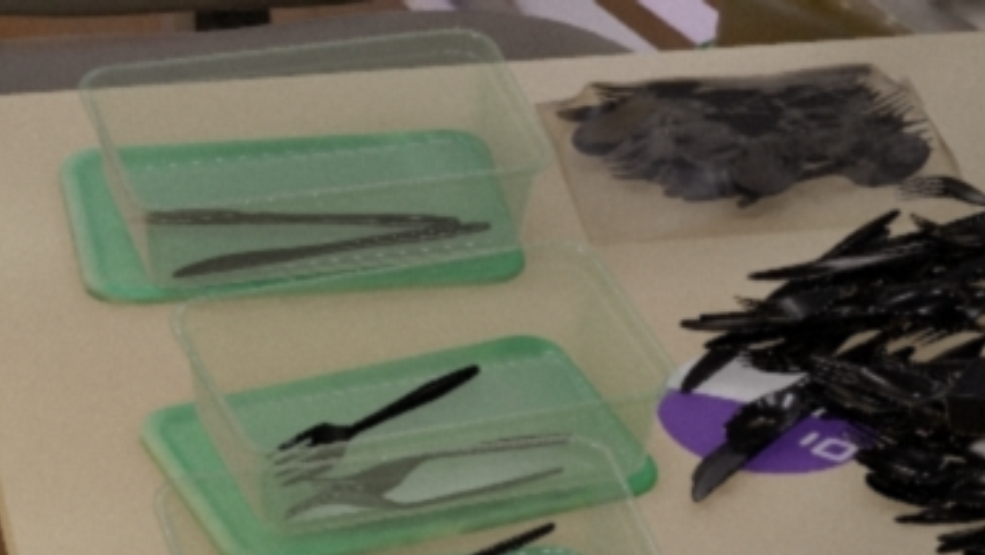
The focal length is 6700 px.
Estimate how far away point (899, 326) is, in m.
3.518
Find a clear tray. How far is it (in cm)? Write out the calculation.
Location: (249, 199)
Endpoints: (105, 182), (543, 130)
Size in the image = sqrt((543 - 105)^2 + (182 - 130)^2) = 441 px
Real size ≈ 24.2 cm
Depth = focal length * real size / size in the image = 6700 * 24.2 / 441 = 367.7 cm
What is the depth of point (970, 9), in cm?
412.2
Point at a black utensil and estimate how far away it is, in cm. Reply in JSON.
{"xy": [962, 270], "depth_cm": 353.0}
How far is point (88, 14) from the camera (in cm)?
433.8
